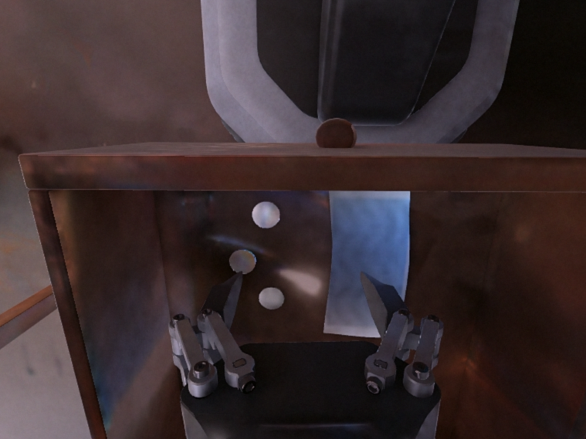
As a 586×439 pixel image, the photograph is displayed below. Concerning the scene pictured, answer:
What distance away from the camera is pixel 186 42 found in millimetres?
692

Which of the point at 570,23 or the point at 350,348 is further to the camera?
the point at 570,23

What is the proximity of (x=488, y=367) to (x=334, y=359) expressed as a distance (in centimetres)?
24.6

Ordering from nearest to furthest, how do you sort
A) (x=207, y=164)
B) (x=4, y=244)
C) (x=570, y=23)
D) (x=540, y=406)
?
(x=207, y=164) < (x=540, y=406) < (x=570, y=23) < (x=4, y=244)

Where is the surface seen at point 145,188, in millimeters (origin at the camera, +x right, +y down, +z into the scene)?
(-75, -16, 150)

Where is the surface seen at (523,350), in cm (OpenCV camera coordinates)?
(18.4, 10.5, 23.7)

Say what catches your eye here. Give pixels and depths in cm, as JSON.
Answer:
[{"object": "pale round disc", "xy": [264, 219], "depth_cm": 26.6}]

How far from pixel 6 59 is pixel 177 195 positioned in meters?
0.807

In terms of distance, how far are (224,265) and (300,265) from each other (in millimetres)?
73

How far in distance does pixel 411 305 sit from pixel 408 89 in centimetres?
26.4

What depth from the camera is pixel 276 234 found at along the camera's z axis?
27.3cm

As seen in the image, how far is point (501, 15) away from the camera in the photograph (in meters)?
0.427

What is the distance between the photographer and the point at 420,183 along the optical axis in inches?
5.85

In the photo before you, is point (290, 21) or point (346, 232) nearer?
point (346, 232)

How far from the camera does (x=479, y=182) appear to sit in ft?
0.487

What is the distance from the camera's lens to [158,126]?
74.6 centimetres

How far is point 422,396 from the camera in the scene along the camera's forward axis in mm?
102

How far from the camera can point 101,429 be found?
19.8 centimetres
